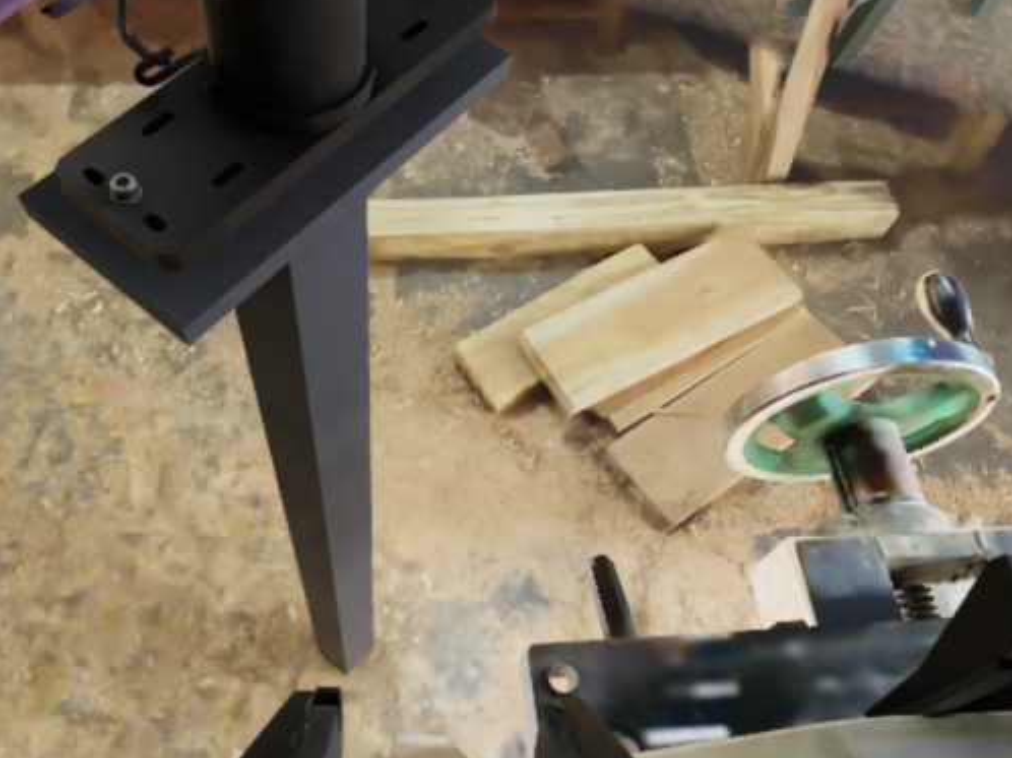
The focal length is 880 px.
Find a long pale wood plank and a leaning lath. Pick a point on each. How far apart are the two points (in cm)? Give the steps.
Long pale wood plank: pixel (807, 214), depth ≈ 149.9 cm
Leaning lath: pixel (821, 11), depth ≈ 140.8 cm
Gap in the image plane ≈ 30.4 cm
Depth gap = 149.9 − 140.8 = 9.1 cm
Distance = √(gap in the image plane² + depth gap²) = √(30.4² + 9.1²) = 31.7 cm
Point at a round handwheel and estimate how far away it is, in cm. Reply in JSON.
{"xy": [779, 401], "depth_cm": 57.7}
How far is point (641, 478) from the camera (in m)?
1.323
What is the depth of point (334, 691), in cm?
9.2
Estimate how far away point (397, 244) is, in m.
1.491
